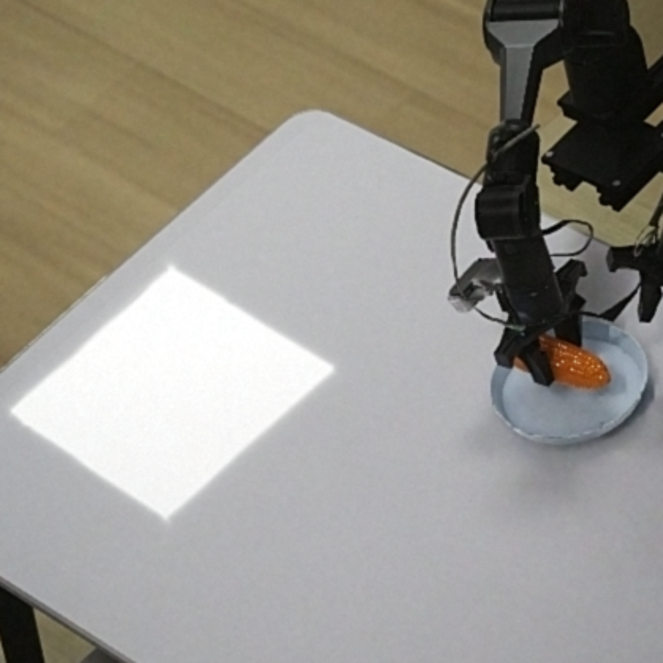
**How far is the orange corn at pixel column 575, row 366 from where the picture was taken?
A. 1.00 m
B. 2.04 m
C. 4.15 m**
C

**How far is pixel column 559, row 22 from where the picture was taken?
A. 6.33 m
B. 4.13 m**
B

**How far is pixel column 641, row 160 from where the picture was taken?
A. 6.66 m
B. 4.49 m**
B

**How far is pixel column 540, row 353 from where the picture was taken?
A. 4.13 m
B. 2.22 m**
A

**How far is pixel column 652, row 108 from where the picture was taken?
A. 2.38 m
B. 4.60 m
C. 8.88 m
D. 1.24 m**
B

